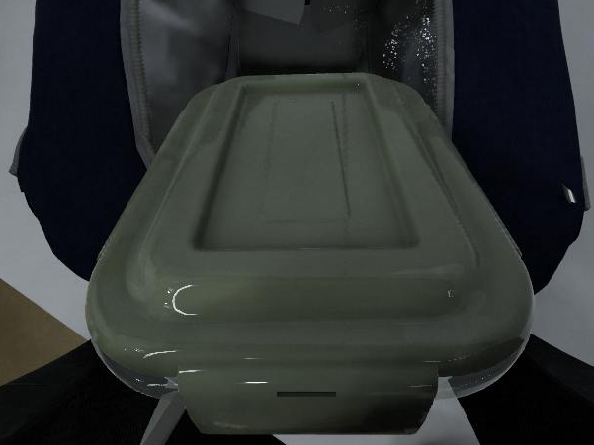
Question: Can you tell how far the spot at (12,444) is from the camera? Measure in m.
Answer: About 0.051 metres.

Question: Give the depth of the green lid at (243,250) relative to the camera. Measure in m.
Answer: Its depth is about 0.075 metres.

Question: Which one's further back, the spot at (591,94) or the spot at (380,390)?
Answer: The spot at (591,94) sits farther back.

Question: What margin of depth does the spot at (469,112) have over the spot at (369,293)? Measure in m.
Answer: By about 0.081 metres.

